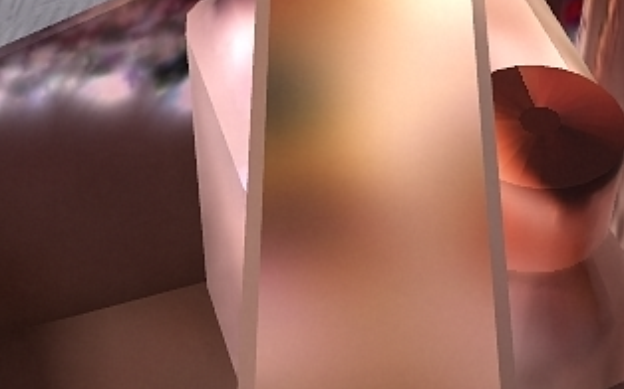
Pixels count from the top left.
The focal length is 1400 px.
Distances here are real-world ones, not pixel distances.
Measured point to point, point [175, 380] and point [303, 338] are 35.9 centimeters apart.
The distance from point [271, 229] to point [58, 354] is 36.7 centimeters.
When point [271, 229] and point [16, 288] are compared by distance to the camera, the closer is point [271, 229].
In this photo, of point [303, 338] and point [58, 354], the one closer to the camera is point [303, 338].
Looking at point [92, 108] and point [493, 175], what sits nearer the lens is point [493, 175].
